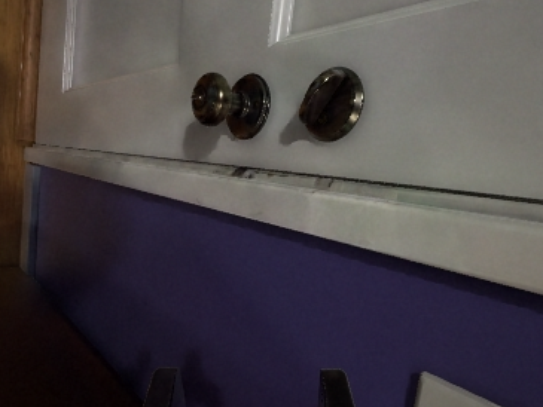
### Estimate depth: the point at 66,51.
About 88.5 cm.

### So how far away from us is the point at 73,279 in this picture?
About 81.3 cm.

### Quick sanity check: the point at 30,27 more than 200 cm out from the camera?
No.

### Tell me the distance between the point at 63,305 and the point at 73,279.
About 9.6 cm.

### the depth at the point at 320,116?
About 33.8 cm.

